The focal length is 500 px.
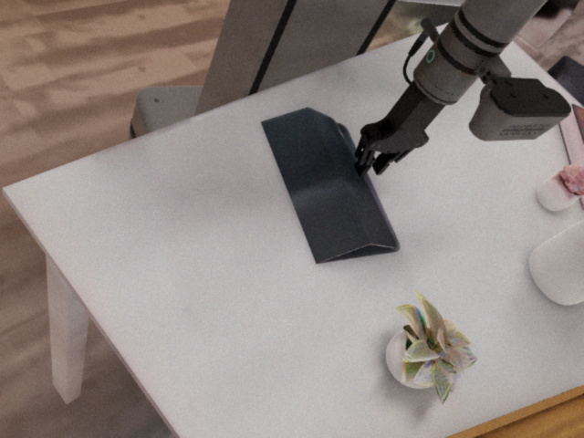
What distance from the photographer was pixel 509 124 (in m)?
0.435

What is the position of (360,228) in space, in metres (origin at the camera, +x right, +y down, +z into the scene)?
(0.080, 0.011, 0.585)

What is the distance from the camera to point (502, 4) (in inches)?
16.70

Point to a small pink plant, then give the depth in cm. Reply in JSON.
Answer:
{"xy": [567, 181], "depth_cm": 75.8}

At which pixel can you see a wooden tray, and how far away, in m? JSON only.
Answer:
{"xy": [522, 413], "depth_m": 0.538}

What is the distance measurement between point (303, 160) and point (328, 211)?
0.078 meters

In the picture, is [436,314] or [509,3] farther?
[436,314]

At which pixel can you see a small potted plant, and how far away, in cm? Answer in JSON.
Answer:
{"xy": [446, 359], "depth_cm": 48.9}

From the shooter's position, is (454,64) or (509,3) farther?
(454,64)

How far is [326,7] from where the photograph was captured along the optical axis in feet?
2.669

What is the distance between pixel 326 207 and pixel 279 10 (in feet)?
1.206

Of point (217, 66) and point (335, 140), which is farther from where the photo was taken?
point (217, 66)

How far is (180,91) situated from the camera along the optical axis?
1.289 m

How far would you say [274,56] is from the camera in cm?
86.4

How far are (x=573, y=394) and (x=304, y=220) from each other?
1.215 feet

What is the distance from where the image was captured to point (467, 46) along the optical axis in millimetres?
460

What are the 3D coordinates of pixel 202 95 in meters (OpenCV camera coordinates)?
(-0.197, -0.271, 1.097)

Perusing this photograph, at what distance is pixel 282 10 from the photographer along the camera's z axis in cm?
78.3

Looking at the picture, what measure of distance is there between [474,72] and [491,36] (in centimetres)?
4.0

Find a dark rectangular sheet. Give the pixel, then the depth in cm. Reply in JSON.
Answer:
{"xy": [312, 166], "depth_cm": 62.5}

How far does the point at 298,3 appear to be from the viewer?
2.568 ft
